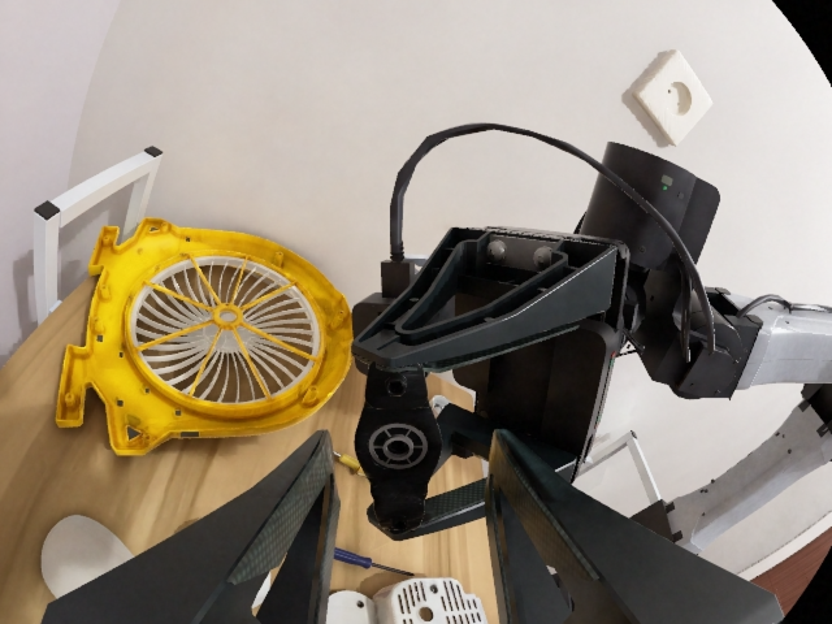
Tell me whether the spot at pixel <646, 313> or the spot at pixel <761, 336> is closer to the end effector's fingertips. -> the spot at pixel <646, 313>
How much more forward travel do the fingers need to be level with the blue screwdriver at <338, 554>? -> 2.8 inches
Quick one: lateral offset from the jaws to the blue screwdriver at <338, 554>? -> left: 2.2 inches
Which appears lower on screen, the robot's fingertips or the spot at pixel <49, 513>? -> the spot at pixel <49, 513>
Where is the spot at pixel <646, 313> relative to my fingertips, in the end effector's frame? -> right: 6.1 inches; down: 0.6 inches; forward: 4.7 inches
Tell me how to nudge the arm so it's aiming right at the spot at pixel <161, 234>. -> left: 10.3 inches; up: 0.5 inches
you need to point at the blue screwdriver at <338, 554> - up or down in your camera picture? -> down
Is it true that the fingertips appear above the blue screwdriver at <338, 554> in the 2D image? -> yes
